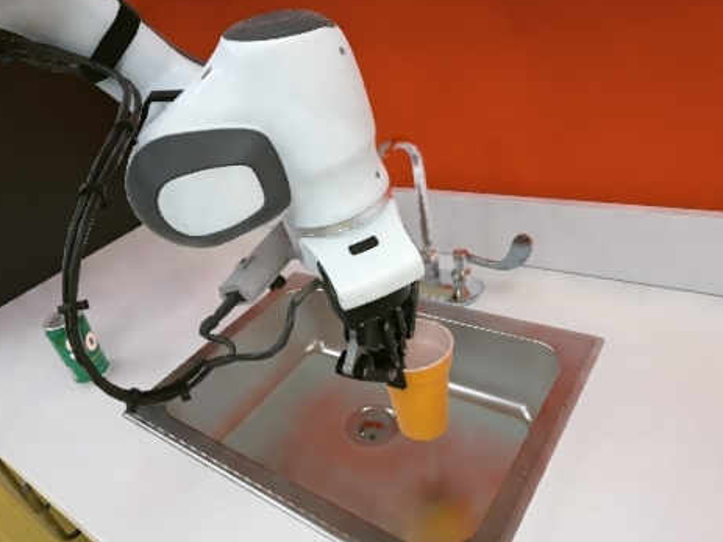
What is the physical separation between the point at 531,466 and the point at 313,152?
14.07 inches

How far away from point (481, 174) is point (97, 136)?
813 mm

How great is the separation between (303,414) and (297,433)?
0.035 meters

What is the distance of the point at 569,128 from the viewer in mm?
687

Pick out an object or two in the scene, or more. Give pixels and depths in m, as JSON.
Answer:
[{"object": "orange cup", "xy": [423, 420], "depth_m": 0.578}]

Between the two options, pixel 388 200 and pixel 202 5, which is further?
pixel 202 5

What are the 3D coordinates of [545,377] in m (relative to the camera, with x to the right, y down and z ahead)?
(0.219, 0.128, 0.659)

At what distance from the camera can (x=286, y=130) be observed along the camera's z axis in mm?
338

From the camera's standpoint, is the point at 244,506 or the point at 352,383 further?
the point at 352,383

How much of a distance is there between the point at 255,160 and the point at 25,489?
610 mm

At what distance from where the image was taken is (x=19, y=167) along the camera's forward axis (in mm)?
984

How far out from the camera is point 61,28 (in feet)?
1.226

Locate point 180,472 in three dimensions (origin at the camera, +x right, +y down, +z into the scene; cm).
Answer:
(-20.0, 22.2, 56.3)

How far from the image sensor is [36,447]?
0.632 m

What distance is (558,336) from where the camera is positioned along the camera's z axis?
654 mm

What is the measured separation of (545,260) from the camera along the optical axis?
77.6 cm

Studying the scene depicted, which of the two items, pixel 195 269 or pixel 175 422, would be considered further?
pixel 195 269

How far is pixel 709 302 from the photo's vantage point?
66.8 cm
